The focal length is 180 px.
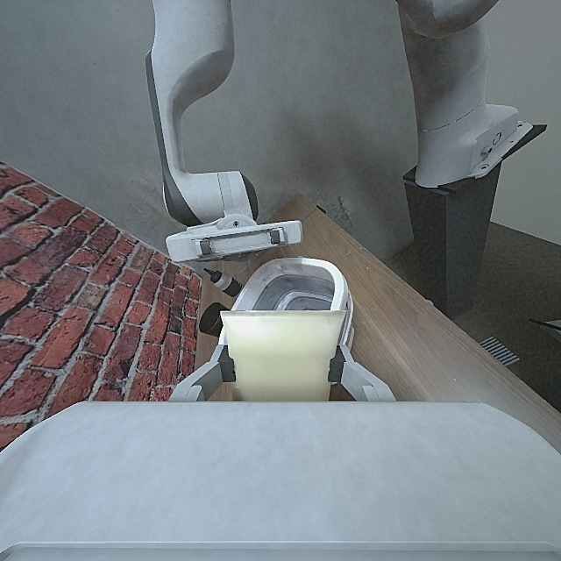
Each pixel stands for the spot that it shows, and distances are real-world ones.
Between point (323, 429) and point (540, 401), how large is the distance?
0.376 meters

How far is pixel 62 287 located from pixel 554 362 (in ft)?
5.929

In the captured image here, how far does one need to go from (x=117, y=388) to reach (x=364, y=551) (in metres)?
0.683

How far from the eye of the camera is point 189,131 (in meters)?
0.698

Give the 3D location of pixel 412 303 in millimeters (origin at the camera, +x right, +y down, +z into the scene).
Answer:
(275, 48, 383)

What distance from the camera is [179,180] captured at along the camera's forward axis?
34.0cm

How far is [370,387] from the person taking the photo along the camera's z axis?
0.096 metres

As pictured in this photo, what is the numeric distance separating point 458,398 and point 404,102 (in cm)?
113.2

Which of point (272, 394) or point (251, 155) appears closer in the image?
point (272, 394)

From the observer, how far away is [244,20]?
57.3 centimetres

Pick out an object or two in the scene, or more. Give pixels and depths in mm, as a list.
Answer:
- squeeze bottle (229, 288): 649 mm

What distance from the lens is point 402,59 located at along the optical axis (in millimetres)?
718

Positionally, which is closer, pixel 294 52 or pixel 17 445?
pixel 17 445

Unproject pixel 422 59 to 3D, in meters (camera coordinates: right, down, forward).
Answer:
(0.277, -0.433, 0.359)

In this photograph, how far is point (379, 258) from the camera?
1382 mm

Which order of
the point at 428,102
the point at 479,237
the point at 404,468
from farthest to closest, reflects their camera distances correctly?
the point at 479,237 → the point at 428,102 → the point at 404,468

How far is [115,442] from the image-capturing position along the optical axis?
0.067 meters

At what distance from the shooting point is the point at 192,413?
77mm
